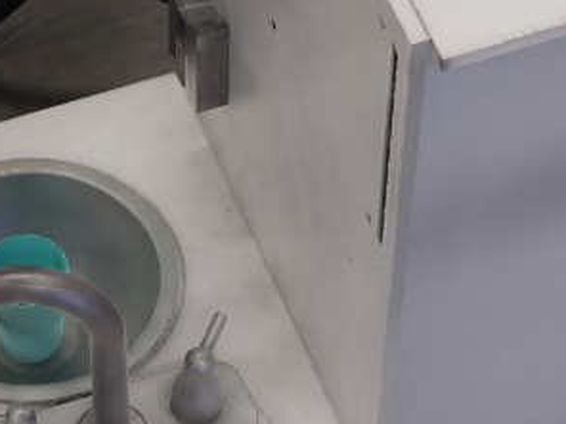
Report the depth value at the tap spout @ (113, 352). Report lengths in meters. Just the number.

1.60

how far away is pixel (2, 384) from the camera in this shot
Report lengths in meters. Just the number.

1.71

Depth estimate for pixel (350, 417), please. Report lengths in meters. Just the number.

1.69

What is the depth value of pixel (50, 314)? Report lengths in meters. Just the number.

1.76

